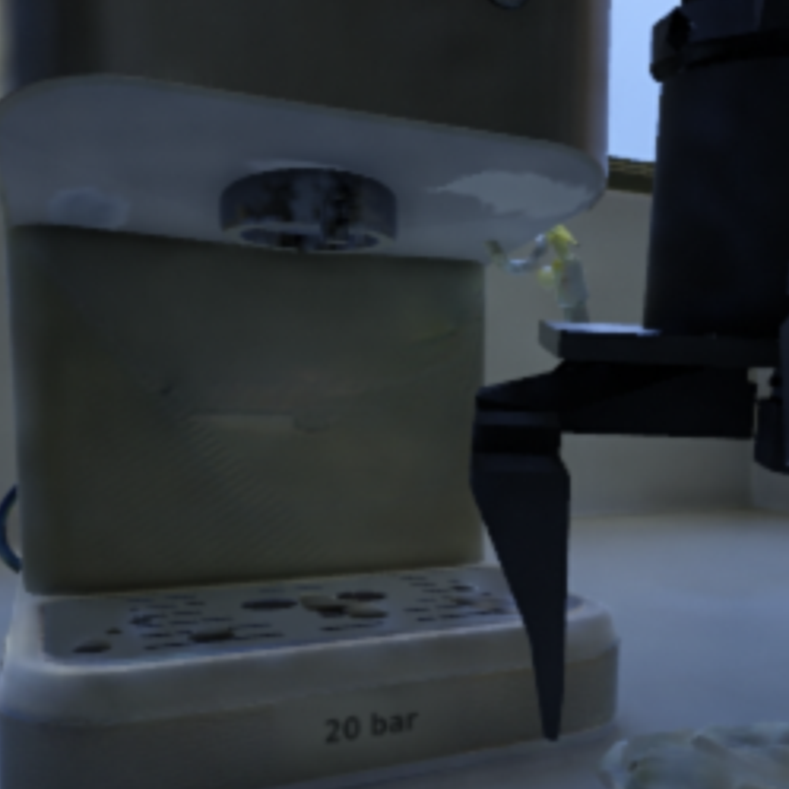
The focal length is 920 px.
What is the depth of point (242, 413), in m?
0.345
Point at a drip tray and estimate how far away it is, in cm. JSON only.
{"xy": [207, 609], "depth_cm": 30.4}
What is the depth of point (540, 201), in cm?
31.3
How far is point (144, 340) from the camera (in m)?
0.327
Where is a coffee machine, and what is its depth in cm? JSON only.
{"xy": [213, 223], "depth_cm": 31.3}
